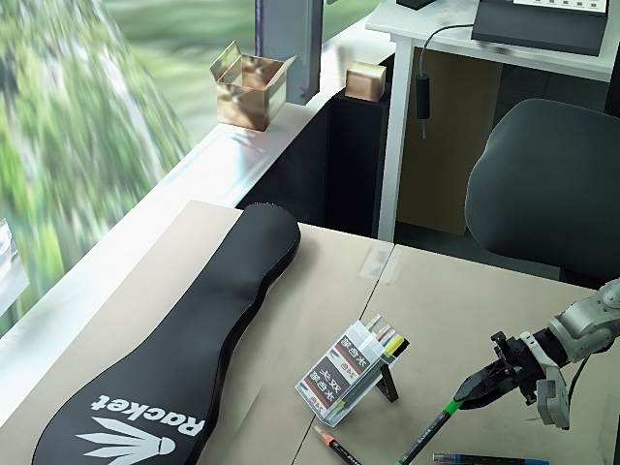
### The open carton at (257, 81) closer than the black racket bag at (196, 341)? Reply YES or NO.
NO.

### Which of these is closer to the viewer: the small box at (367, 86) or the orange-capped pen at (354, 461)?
The orange-capped pen.

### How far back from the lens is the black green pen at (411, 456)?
About 113 cm.

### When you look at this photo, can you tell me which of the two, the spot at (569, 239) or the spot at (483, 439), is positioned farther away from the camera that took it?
The spot at (569, 239).

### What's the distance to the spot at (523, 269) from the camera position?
About 283 cm.

